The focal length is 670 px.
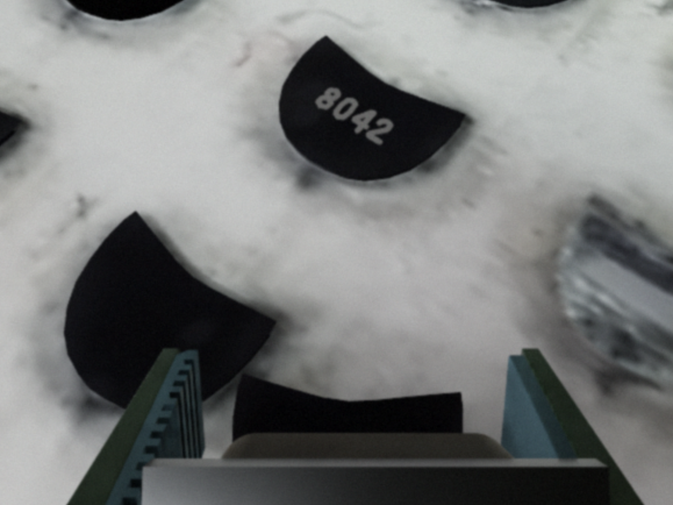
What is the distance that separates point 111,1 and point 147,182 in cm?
7.1

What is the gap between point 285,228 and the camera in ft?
0.603

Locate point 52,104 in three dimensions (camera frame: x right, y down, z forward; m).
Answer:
(-0.087, -0.045, 0.203)

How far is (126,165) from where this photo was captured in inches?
7.61

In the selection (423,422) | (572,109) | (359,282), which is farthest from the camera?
(572,109)

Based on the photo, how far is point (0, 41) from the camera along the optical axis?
215mm

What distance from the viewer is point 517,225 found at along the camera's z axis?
0.184 m

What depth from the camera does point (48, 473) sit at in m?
0.155

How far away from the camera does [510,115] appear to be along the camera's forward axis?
20.0 cm

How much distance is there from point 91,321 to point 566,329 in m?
0.120

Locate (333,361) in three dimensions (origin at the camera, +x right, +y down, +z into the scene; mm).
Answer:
(-1, 27, 167)

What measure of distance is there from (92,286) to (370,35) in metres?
0.116

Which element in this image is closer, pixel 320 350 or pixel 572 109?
pixel 320 350

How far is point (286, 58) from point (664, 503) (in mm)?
159

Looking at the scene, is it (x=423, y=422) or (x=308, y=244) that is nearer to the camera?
(x=423, y=422)

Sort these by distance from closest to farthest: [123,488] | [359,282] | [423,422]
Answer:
[123,488], [423,422], [359,282]

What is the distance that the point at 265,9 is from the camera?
0.723 ft

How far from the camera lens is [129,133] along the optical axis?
19.8 centimetres

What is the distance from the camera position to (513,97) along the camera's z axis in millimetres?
203

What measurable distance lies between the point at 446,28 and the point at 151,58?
0.314 feet

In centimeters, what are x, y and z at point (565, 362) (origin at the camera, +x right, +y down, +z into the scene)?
(5.7, 2.7, 16.7)

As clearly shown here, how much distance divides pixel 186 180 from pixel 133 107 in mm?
33

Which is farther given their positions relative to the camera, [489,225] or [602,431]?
[489,225]
